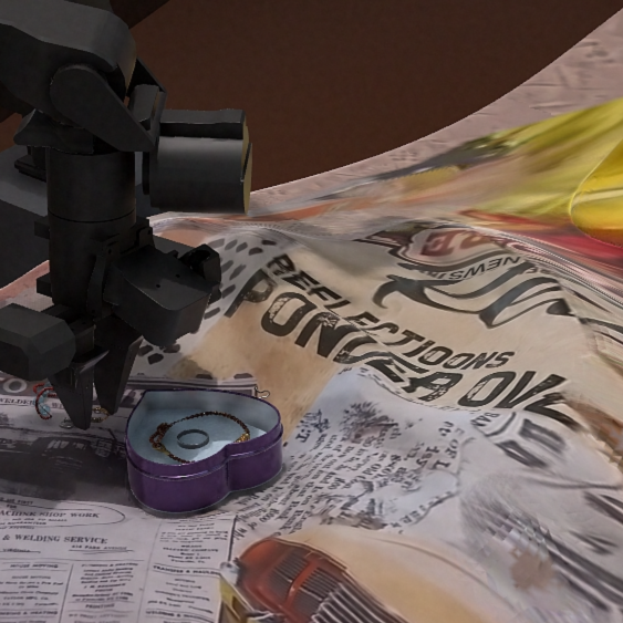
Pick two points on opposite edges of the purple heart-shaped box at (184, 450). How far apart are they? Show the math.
Actual size ≈ 10.3 cm
Edge pixels: (125, 450), (282, 450)
Size in the image = 282 - 125 = 157 px
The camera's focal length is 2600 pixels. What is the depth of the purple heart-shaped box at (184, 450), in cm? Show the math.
Depth = focal length × actual size / size in the image = 2600 × 10.3 / 157 = 170.6 cm
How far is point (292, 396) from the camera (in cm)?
177.2
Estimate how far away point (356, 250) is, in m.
1.911
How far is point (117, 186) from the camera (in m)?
1.652
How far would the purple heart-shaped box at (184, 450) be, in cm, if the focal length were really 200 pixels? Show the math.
Depth = focal length × actual size / size in the image = 200 × 10.3 / 157 = 13.1 cm
